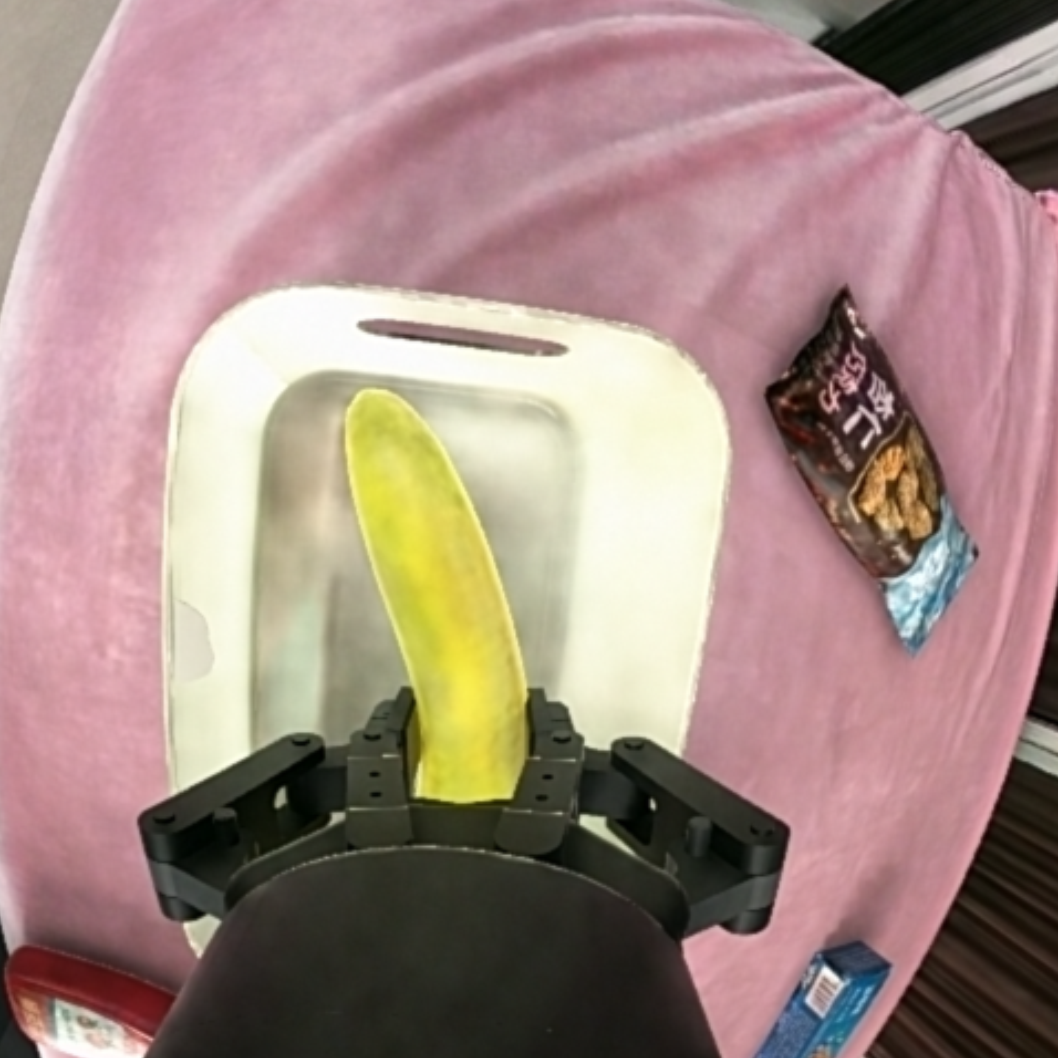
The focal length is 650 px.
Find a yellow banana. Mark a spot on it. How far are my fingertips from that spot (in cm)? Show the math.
Where the fingertips would meet: at (472, 722), depth ≈ 19.5 cm
Yellow banana: at (443, 563), depth ≈ 17.0 cm
Forward = object depth - fingertip depth = 17.0 - 19.5 = -2.5 cm
Right of the fingertips ≈ -0.6 cm
Down from the fingertips ≈ -5.6 cm
Distance = sqrt(forward^2 + right^2 + down^2) = sqrt((-2.5)^2 + (-0.6)^2 + (-5.6)^2) = 6.2 cm
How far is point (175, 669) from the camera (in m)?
0.158
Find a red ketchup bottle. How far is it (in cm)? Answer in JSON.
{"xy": [74, 1014], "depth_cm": 20.5}
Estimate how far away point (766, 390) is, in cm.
30.5
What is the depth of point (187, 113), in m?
0.250
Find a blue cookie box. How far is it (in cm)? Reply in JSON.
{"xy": [815, 1008], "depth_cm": 32.2}
